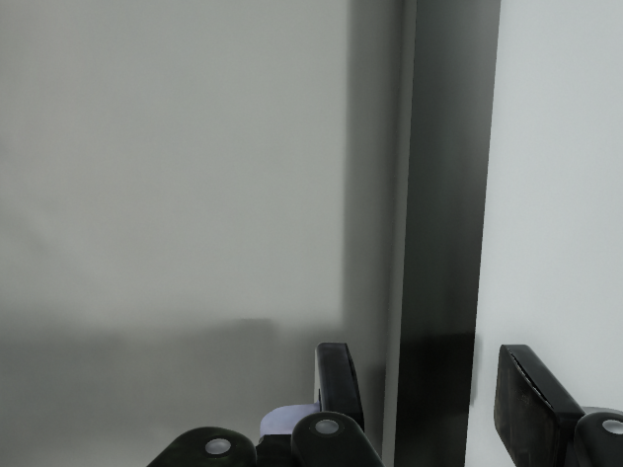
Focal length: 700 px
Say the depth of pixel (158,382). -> 18.6cm.
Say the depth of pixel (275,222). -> 17.8cm.
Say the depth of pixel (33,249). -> 17.4cm.
